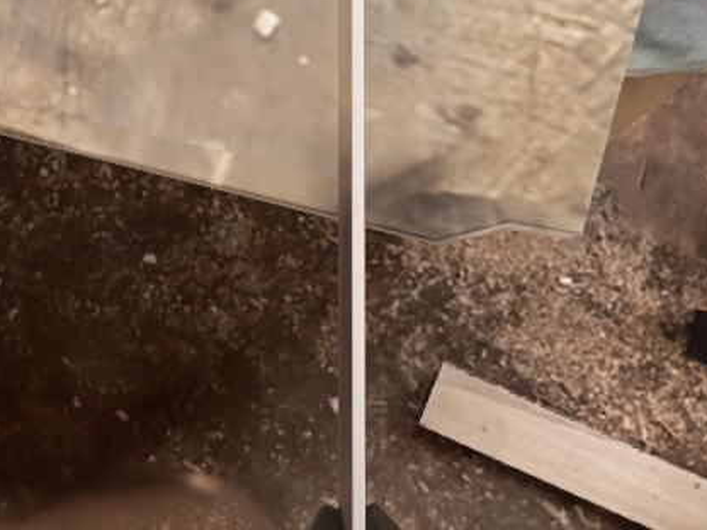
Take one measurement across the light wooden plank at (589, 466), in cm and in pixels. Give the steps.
Physical size ~ 7.5 cm
Endpoints: (576, 495), (604, 433)
Size in the image = sqrt((604 - 576)**2 + (495 - 433)**2) = 68 px
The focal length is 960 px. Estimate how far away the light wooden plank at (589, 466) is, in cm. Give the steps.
Depth = focal length * physical size / size in the image = 960 * 7.5 / 68 = 105.9 cm
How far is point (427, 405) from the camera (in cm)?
107.4
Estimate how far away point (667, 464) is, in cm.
103.7
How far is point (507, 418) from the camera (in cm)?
106.2
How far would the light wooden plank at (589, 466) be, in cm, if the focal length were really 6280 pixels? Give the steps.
Depth = focal length * physical size / size in the image = 6280 * 7.5 / 68 = 692.6 cm
